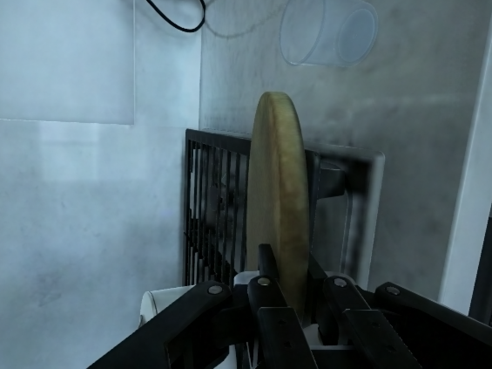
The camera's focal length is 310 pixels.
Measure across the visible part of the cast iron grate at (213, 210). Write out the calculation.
Physical size: about 24.2 cm
Edge pixels: (211, 265), (218, 134)
Size in pixels = sqrt((218 - 211)^2 + (265 - 134)^2) = 131 px
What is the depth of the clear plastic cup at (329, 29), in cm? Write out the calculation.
Physical size: about 8.8 cm
Edge pixels: (279, 28), (377, 30)
Size in pixels = sqrt((377 - 279)^2 + (30 - 28)^2) = 98 px
Distance from the camera = focal length * physical size / size in pixels = 310 * 8.8 / 98 = 27.8 cm
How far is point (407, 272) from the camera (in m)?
0.255
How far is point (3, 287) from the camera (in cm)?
67.6
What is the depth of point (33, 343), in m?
0.722
